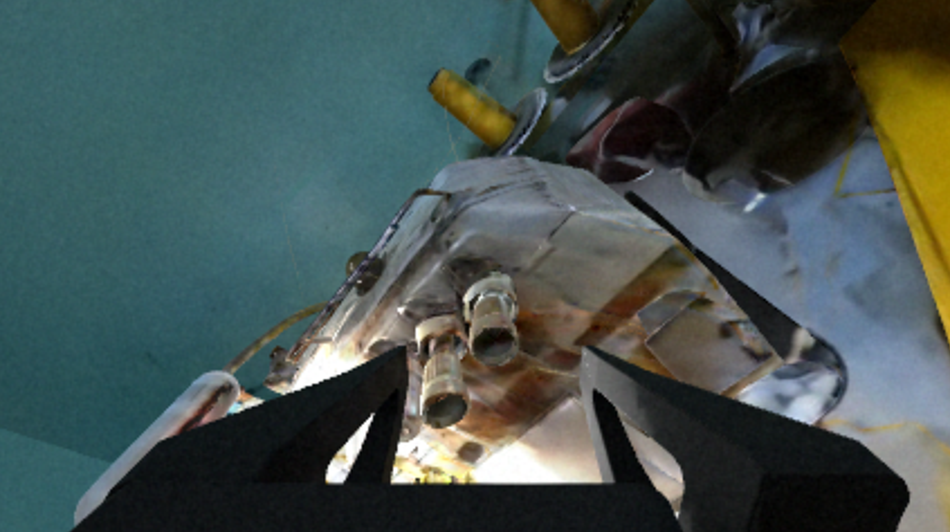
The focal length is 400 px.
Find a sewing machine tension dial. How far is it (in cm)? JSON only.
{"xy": [492, 344], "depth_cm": 14.5}
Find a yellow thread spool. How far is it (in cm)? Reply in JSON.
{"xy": [457, 95], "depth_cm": 40.6}
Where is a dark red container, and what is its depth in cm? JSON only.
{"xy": [638, 142], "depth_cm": 40.1}
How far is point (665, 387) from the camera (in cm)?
8.1
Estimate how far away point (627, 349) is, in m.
0.20
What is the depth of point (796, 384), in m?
0.20
